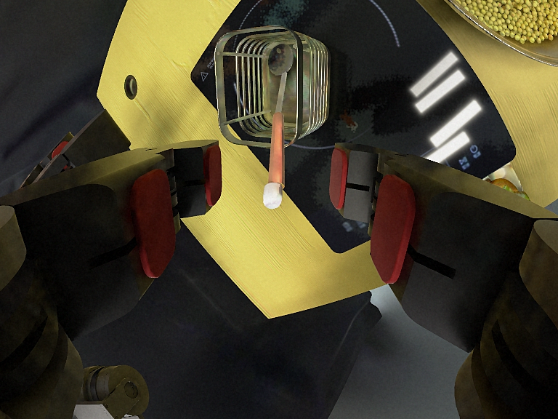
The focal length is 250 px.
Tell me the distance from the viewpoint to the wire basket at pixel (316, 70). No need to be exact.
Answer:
19 centimetres.
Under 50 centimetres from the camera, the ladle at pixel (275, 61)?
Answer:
Yes.
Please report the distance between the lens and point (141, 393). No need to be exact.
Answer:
24 centimetres.
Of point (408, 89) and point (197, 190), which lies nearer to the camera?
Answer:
Point (197, 190).
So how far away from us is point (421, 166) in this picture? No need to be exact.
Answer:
8 centimetres.
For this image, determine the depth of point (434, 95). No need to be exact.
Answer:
20 centimetres.
